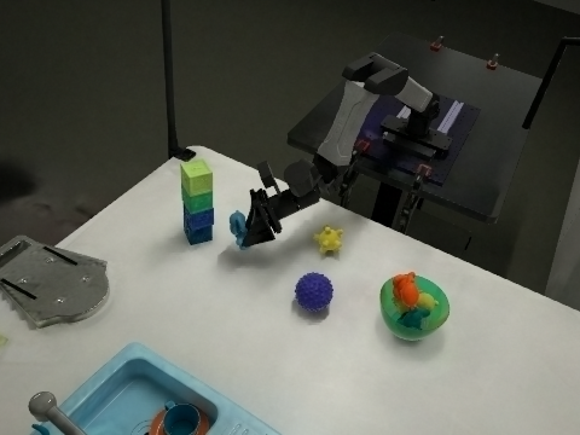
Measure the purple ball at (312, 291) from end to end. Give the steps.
Actual size: about 8.1 cm
Edges: (294, 291), (332, 291)
Apparent size = 332 - 294 = 38 px
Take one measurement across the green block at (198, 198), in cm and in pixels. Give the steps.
Actual size: about 6.7 cm
Edges: (182, 198), (212, 198)
Apparent size = 212 - 182 = 30 px
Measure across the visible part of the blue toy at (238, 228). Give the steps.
Actual size: about 9.0 cm
Edges: (235, 212), (242, 249)
Apparent size = sqrt((242 - 235)^2 + (249 - 212)^2) = 38 px
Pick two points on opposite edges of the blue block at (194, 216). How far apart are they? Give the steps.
Actual size: about 7.2 cm
Edges: (183, 216), (213, 216)
Apparent size = 213 - 183 = 30 px
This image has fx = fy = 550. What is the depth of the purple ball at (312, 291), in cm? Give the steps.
Depth = focal length * actual size / apparent size = 550 * 8.1 / 38 = 117.2 cm
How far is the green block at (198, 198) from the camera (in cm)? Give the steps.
Depth = focal length * actual size / apparent size = 550 * 6.7 / 30 = 122.8 cm
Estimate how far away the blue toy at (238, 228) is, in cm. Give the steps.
Depth = focal length * actual size / apparent size = 550 * 9.0 / 38 = 130.3 cm
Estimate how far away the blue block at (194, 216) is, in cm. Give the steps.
Depth = focal length * actual size / apparent size = 550 * 7.2 / 30 = 132.0 cm
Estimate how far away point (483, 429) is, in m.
1.067
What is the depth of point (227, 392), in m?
1.048
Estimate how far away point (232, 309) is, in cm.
119.0
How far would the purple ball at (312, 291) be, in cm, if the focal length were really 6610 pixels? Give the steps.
Depth = focal length * actual size / apparent size = 6610 * 8.1 / 38 = 1409.0 cm
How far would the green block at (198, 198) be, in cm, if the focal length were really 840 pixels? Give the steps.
Depth = focal length * actual size / apparent size = 840 * 6.7 / 30 = 187.6 cm
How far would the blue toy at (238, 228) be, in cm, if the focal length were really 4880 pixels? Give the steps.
Depth = focal length * actual size / apparent size = 4880 * 9.0 / 38 = 1155.8 cm
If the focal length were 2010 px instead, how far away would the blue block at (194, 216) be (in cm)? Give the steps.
Depth = focal length * actual size / apparent size = 2010 * 7.2 / 30 = 482.4 cm
